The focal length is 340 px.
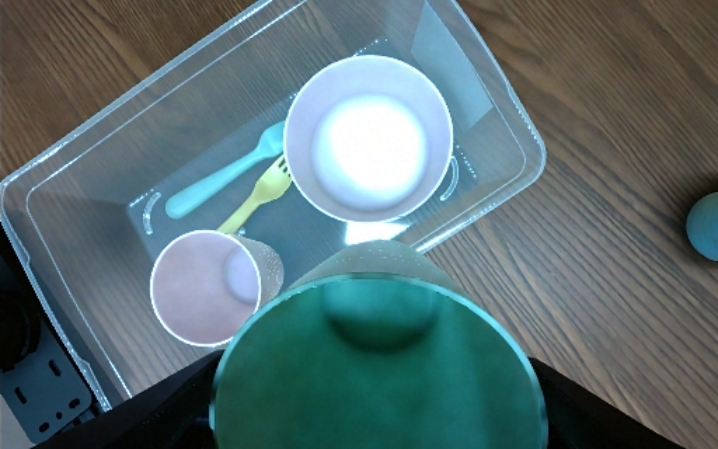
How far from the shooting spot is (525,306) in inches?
11.32

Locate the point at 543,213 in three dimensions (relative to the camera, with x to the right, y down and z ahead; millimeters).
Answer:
(156, -9, 288)

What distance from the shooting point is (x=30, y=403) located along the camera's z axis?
0.968 feet

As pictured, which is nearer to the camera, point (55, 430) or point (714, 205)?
point (714, 205)

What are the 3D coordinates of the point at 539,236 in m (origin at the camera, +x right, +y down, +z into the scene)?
(0.153, 0.010, 0.288)

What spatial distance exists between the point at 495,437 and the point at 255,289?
0.810 feet

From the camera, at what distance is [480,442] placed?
0.095 metres

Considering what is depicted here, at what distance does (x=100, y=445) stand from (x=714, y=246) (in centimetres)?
36.1

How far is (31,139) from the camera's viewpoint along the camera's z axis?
331 mm

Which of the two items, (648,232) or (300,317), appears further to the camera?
(648,232)

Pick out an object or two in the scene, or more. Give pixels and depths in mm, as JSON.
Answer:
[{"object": "pink bowl", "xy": [401, 129], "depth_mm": 278}, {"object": "yellow fork", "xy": [276, 180], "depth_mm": 301}, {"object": "pink cup", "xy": [225, 291], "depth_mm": 296}]

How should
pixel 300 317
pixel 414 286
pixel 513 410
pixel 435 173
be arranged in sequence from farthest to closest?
pixel 435 173
pixel 414 286
pixel 300 317
pixel 513 410

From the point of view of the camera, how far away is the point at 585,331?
28.3cm

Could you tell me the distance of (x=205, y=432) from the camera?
7.9cm

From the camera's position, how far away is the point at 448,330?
137mm

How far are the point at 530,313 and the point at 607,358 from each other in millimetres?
71

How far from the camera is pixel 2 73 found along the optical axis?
336mm

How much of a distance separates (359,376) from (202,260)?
181 millimetres
